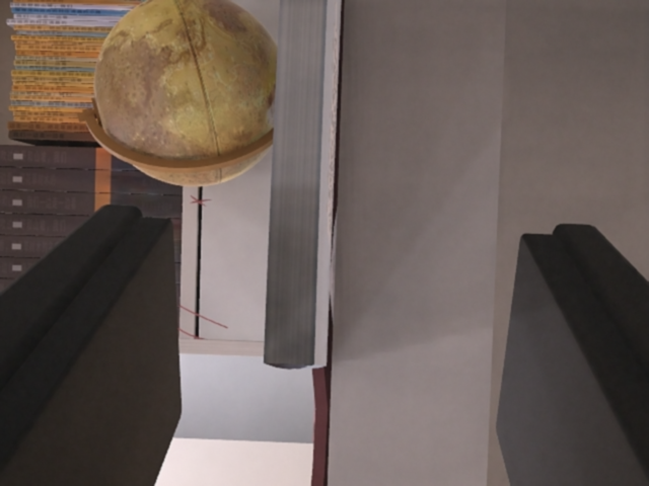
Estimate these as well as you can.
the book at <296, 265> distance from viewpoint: 78 mm
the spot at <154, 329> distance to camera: 69 mm
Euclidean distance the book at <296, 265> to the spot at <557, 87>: 131 mm
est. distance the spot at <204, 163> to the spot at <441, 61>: 658 mm
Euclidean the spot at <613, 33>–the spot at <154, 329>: 156 mm
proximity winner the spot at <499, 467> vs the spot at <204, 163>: The spot at <499, 467>
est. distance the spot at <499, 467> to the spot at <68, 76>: 904 mm
